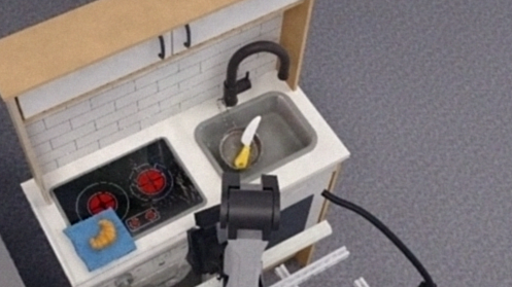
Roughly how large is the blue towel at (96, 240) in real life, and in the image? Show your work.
Actual size ≈ 10.9 cm
Opposite edges: (76, 252), (124, 226)
Apparent size = √((124 − 76)² + (252 − 226)²) = 55 px
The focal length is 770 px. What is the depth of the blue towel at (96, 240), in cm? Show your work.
Depth = focal length × actual size / apparent size = 770 × 10.9 / 55 = 152.6 cm
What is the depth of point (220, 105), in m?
1.739
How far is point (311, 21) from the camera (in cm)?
270.4
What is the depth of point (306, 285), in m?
2.226
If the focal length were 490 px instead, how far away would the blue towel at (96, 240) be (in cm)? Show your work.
Depth = focal length × actual size / apparent size = 490 × 10.9 / 55 = 97.1 cm
